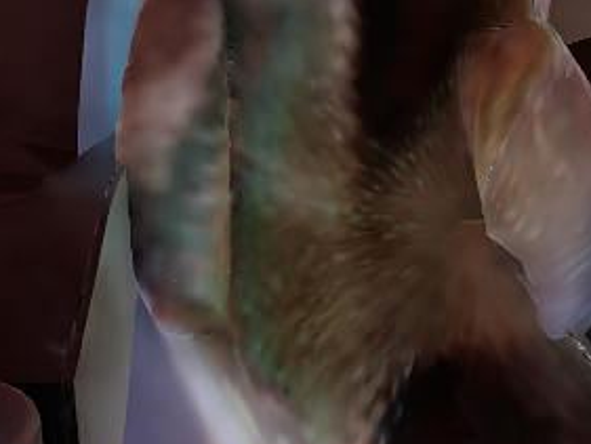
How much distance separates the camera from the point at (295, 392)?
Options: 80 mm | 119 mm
119 mm
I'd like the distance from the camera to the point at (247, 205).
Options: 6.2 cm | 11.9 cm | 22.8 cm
11.9 cm
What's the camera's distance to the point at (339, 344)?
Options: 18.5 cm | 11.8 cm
11.8 cm
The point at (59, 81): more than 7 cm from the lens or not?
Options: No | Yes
Yes
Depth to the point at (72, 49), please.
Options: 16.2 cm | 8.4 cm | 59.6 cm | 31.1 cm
16.2 cm
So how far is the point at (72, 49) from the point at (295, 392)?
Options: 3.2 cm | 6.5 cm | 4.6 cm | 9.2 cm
6.5 cm
